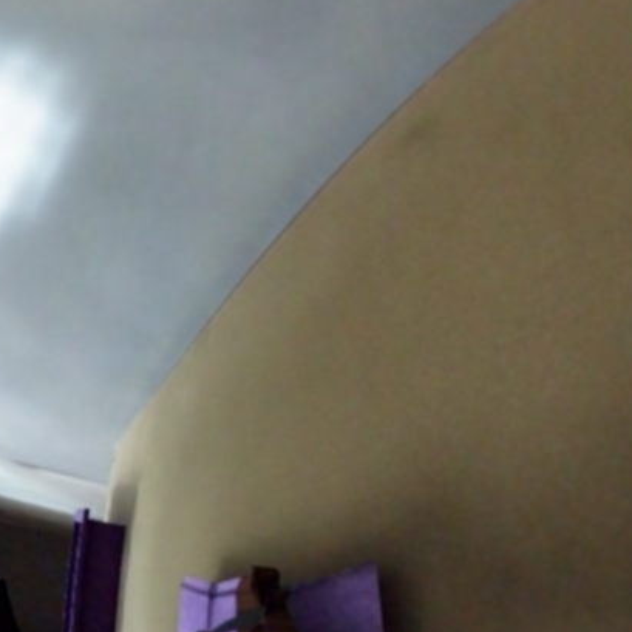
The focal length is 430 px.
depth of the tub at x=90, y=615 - 42.3 centimeters.
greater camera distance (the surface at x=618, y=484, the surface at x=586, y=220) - The surface at x=586, y=220.
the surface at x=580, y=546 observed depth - 7.8 centimeters.
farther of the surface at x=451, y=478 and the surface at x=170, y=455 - The surface at x=170, y=455.
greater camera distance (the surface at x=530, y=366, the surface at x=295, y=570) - The surface at x=295, y=570.
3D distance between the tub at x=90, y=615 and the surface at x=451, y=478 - 58.6 centimeters.
